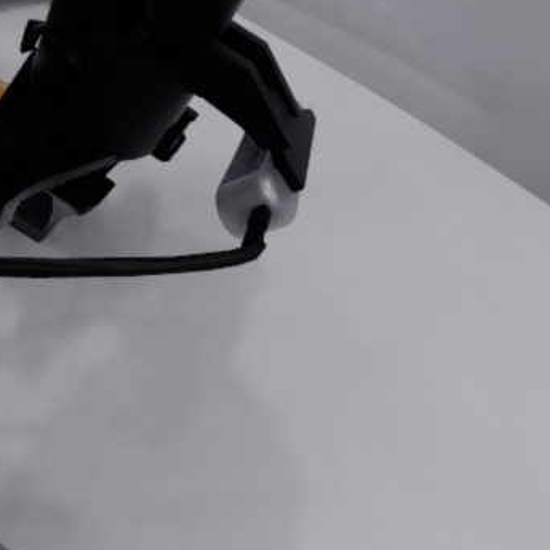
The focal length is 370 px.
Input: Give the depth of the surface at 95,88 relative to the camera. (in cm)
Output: 10.2
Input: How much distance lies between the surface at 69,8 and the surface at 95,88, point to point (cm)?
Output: 2.5
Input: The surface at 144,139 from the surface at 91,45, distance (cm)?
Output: 4.3
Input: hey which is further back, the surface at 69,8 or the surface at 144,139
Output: surface at 144,139
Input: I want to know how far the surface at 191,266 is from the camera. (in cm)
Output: 10.9
